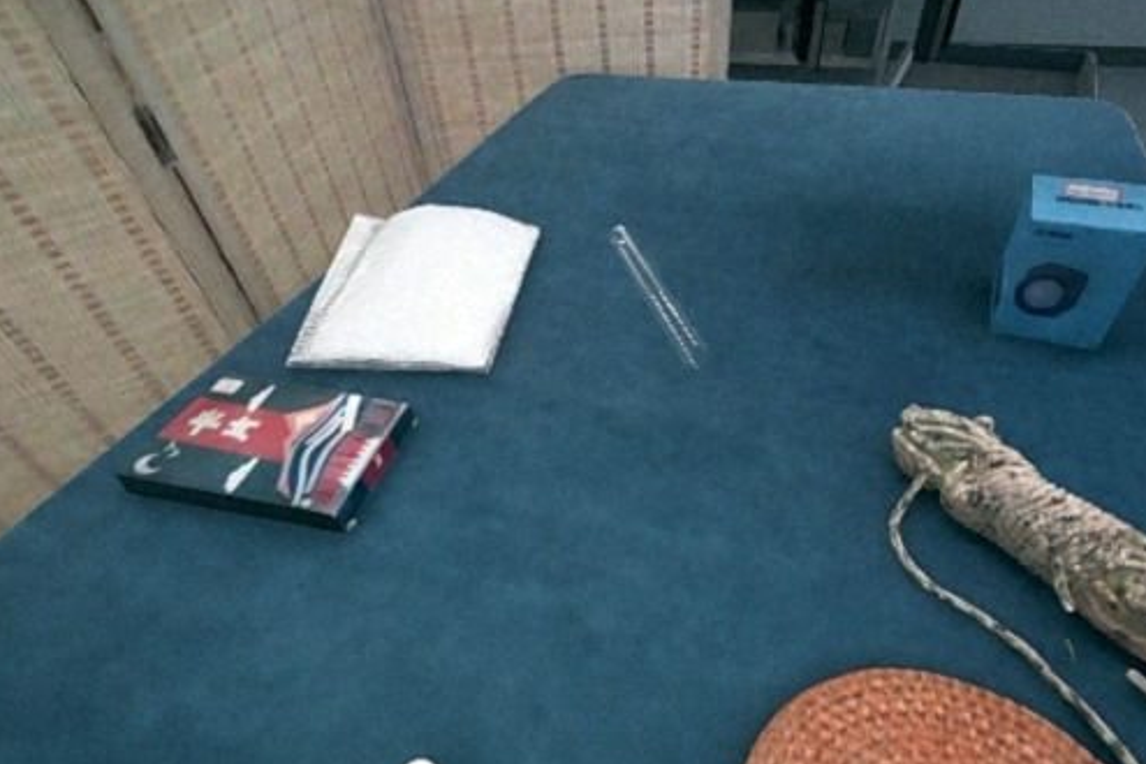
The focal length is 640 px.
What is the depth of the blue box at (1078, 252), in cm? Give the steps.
Actual span: about 10.9 cm
Edge pixels: (1062, 344), (1092, 180)
Span in the image = sqrt((1092 - 1062)^2 + (344 - 180)^2) = 167 px
Distance = focal length * actual span / span in the image = 640 * 10.9 / 167 = 41.8 cm
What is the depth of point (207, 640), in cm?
32.9
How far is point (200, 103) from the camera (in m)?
0.608
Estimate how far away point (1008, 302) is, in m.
0.449
